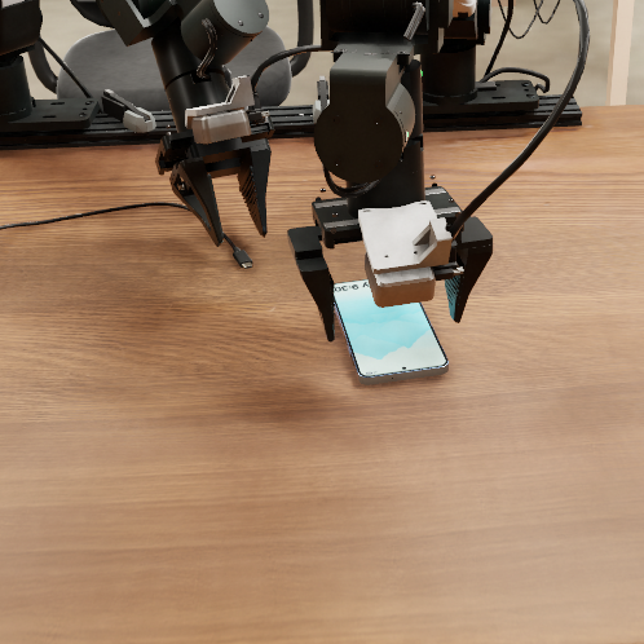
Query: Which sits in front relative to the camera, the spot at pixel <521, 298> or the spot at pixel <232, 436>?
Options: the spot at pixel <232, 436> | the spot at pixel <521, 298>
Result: the spot at pixel <232, 436>
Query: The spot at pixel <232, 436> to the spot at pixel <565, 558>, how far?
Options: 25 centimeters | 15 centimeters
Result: 25 centimeters
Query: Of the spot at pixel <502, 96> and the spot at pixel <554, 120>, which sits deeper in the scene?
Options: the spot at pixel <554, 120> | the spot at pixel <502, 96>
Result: the spot at pixel <502, 96>
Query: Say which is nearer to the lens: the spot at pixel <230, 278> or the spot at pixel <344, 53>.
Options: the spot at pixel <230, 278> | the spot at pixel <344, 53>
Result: the spot at pixel <344, 53>
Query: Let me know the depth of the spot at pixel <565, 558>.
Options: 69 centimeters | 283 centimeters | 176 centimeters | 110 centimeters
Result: 69 centimeters
